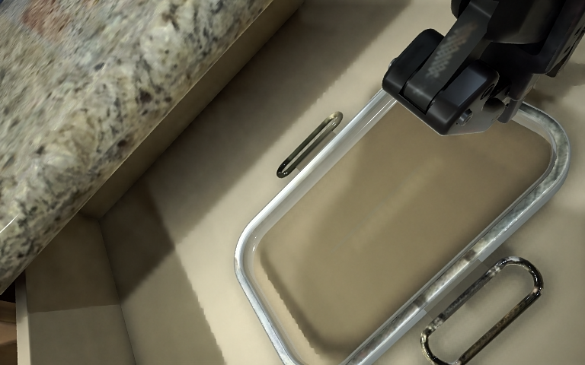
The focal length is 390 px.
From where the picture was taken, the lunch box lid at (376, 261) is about 8.4 inches away.
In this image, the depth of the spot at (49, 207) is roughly 8.0 inches.
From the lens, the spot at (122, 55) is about 7.7 inches away.
